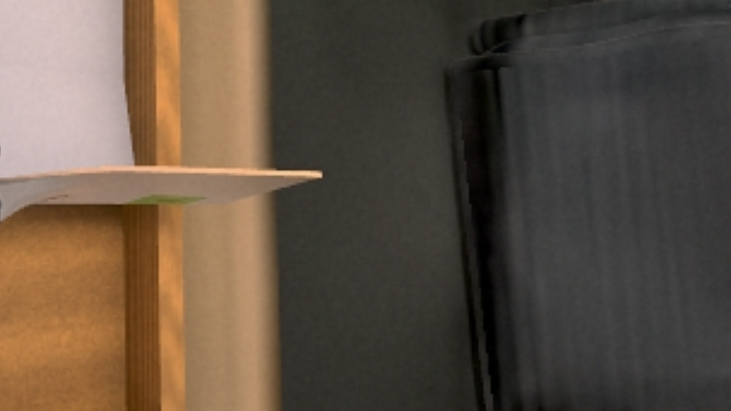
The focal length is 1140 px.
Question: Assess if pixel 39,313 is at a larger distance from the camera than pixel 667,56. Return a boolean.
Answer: False

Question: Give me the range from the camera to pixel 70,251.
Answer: About 31.0 cm

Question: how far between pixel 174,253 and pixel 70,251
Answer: About 2.8 cm

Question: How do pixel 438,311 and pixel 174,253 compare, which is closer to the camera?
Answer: Pixel 174,253

